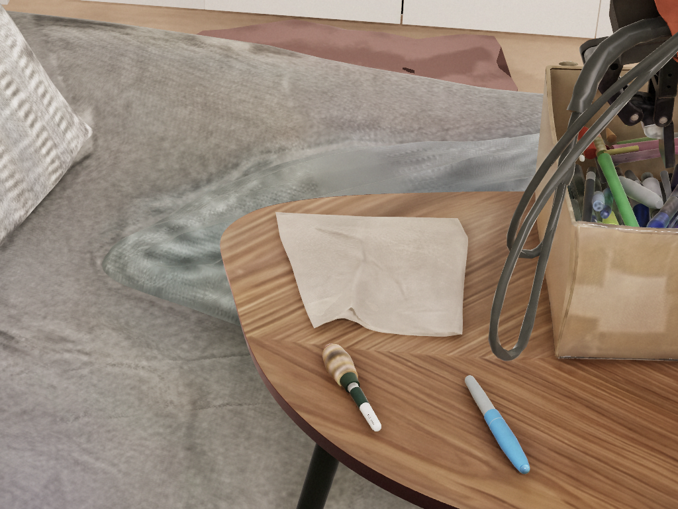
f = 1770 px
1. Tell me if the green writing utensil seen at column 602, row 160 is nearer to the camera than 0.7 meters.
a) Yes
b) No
b
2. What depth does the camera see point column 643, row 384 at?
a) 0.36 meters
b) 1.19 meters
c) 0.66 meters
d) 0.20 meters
b
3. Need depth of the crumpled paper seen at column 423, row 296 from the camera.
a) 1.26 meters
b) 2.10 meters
a
